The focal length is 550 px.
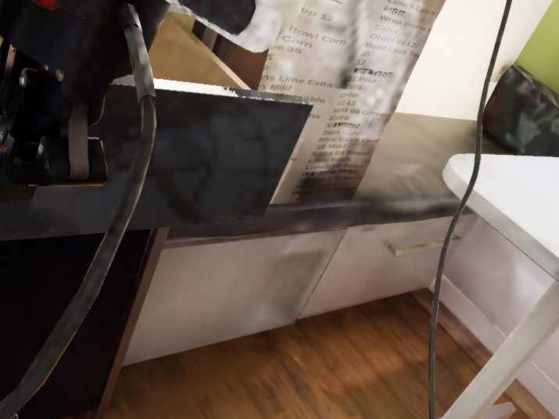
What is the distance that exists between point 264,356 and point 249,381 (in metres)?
0.104

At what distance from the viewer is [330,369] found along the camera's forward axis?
150.5cm

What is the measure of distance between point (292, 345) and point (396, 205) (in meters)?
0.481

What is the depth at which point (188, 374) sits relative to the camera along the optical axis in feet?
4.314

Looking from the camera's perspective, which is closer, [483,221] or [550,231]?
[550,231]

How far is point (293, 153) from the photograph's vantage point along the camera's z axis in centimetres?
109.3

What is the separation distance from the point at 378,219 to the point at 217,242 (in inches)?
18.76

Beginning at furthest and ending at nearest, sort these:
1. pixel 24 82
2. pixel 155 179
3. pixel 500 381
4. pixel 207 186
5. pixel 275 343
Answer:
1. pixel 275 343
2. pixel 500 381
3. pixel 207 186
4. pixel 155 179
5. pixel 24 82

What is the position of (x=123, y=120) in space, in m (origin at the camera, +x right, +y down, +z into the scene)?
(-0.121, -0.069, 0.427)

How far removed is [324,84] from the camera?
1002mm

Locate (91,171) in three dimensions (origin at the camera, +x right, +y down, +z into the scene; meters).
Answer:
(-0.090, -0.018, 0.263)

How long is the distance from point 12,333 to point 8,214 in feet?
1.412

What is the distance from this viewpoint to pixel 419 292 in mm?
1993

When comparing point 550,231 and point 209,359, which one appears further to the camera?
point 209,359

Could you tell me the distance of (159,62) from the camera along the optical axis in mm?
701

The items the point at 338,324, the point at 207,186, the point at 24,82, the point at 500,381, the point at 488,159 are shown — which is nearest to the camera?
the point at 24,82

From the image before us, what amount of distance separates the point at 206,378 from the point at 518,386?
1.056 m

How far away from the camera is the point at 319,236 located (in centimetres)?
137.3

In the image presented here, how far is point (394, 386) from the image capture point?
1545mm

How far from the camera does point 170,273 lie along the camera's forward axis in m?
1.143

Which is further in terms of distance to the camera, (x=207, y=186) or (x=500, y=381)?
(x=500, y=381)

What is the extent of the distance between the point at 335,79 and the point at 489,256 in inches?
43.93

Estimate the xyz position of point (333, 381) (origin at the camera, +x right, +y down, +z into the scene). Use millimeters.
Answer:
(145, 462, 1472)
